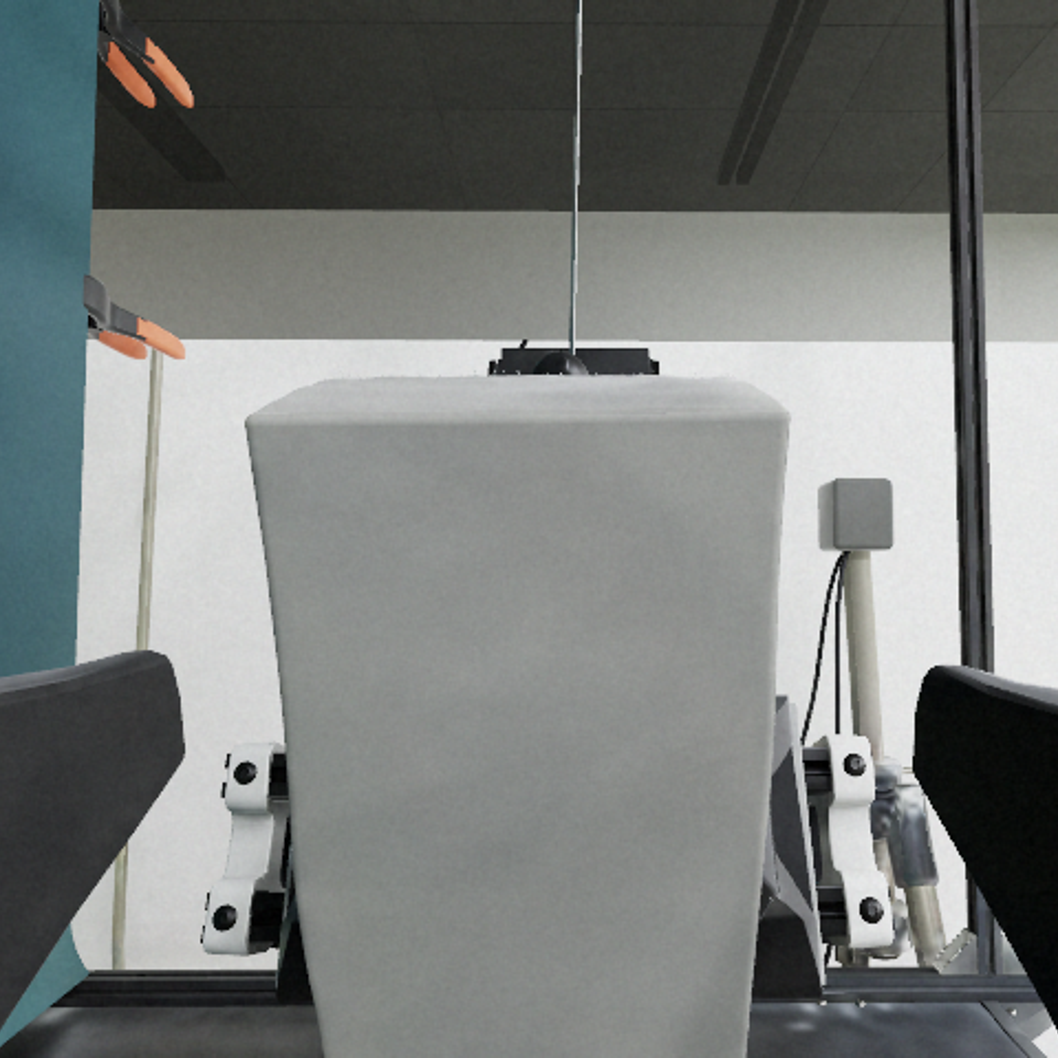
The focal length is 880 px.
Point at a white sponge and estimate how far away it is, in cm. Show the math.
Location: (543, 794)
Endpoints: (282, 714), (775, 714)
Size in pixels = 775 − 282 = 493 px
True size ≈ 5.7 cm
Distance from the camera = focal length × true size / size in pixels = 880 × 5.7 / 493 = 10.2 cm
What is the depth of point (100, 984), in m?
0.679
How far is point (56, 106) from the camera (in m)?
0.678
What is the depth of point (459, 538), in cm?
9.5
